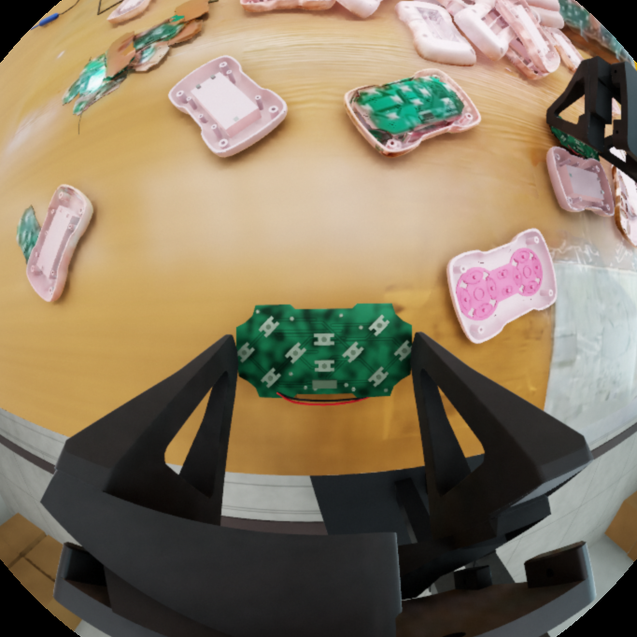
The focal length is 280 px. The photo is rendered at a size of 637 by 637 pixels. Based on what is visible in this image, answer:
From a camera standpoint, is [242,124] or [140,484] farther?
[242,124]

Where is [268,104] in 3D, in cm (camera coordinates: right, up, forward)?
(-3.3, 13.9, 14.1)

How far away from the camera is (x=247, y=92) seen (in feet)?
0.461

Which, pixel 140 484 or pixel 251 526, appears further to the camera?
pixel 251 526

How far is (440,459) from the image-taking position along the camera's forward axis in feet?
0.274

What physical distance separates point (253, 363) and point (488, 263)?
0.488 feet

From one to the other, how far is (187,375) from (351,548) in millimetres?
63

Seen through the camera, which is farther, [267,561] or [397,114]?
[397,114]

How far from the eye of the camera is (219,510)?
8.2 cm

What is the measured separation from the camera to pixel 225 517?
97.0 centimetres

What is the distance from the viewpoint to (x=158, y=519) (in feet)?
0.104

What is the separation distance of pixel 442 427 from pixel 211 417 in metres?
0.085

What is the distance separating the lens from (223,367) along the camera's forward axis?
3.78 inches

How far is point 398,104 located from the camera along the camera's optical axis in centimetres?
12.8

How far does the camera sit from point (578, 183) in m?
0.132

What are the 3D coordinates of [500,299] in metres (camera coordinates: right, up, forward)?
(0.115, 0.011, 0.150)

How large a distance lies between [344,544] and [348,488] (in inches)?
31.79
